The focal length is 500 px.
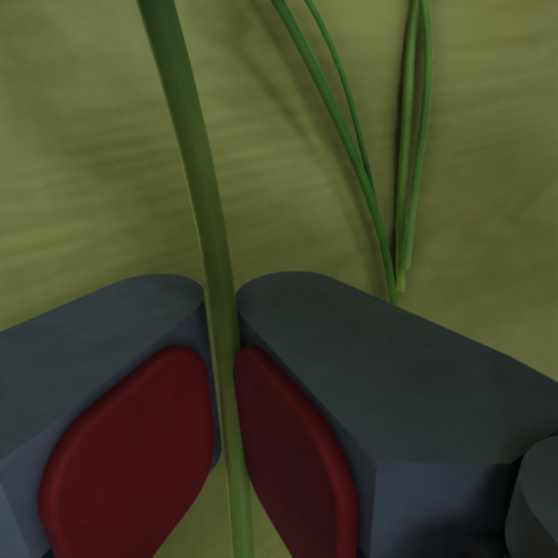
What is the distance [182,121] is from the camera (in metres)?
0.062

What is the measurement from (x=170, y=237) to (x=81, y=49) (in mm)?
76

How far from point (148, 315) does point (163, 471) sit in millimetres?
23

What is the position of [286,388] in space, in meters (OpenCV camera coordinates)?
(0.001, 0.014, 0.062)

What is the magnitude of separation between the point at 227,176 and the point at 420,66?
0.400 feet

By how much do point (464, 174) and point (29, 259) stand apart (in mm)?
231

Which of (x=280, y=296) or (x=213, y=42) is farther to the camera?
(x=213, y=42)

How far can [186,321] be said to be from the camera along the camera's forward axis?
2.99 inches

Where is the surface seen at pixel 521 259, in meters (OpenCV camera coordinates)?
(0.160, -0.013, 0.328)

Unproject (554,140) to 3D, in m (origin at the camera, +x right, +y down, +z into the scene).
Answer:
(0.178, -0.089, 0.320)

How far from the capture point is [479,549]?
5.3 centimetres

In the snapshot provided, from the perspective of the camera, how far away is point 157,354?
7.0 centimetres

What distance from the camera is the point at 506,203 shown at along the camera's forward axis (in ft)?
1.014

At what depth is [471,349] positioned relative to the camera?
6.6 cm

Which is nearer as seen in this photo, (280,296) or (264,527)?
(280,296)

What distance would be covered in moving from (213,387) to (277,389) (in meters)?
0.029

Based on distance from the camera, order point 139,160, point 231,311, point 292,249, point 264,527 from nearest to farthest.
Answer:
1. point 231,311
2. point 139,160
3. point 292,249
4. point 264,527

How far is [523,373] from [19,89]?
181 mm

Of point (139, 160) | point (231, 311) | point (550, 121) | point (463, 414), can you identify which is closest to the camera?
point (463, 414)

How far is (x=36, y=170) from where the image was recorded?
0.589 ft

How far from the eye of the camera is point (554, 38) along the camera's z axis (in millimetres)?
300

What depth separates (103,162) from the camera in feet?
0.623

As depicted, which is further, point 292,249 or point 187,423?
point 292,249
